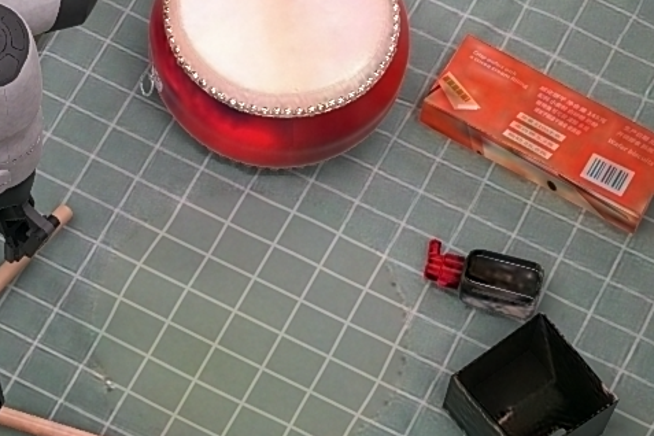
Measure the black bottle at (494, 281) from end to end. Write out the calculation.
Physical size ≈ 7.3 cm
Edges: (462, 273), (540, 293)
Size in pixels = √((540 − 462)² + (293 − 273)²) = 81 px
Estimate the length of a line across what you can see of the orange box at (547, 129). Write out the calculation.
Physical size ≈ 9.5 cm
Edges: (523, 176), (570, 88)
Size in pixels = √((570 − 523)² + (176 − 88)²) = 100 px
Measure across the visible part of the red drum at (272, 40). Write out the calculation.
Physical size ≈ 24.2 cm
Edges: (152, 6), (402, 78)
Size in pixels = √((402 − 152)² + (78 − 6)²) = 260 px
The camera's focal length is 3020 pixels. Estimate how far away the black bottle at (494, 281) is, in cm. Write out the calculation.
Distance = focal length × physical size ÷ size in pixels = 3020 × 7.3 ÷ 81 = 272.2 cm
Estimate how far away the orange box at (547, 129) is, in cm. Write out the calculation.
Distance = focal length × physical size ÷ size in pixels = 3020 × 9.5 ÷ 100 = 286.9 cm
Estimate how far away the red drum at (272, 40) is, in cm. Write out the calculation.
Distance = focal length × physical size ÷ size in pixels = 3020 × 24.2 ÷ 260 = 281.1 cm
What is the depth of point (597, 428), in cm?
270.2
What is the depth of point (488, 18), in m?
2.948
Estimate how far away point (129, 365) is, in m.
2.758
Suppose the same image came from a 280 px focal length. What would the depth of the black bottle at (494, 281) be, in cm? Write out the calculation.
Distance = focal length × physical size ÷ size in pixels = 280 × 7.3 ÷ 81 = 25.2 cm
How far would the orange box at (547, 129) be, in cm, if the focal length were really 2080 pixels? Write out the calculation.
Distance = focal length × physical size ÷ size in pixels = 2080 × 9.5 ÷ 100 = 197.6 cm
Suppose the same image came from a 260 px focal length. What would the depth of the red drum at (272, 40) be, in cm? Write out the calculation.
Distance = focal length × physical size ÷ size in pixels = 260 × 24.2 ÷ 260 = 24.2 cm
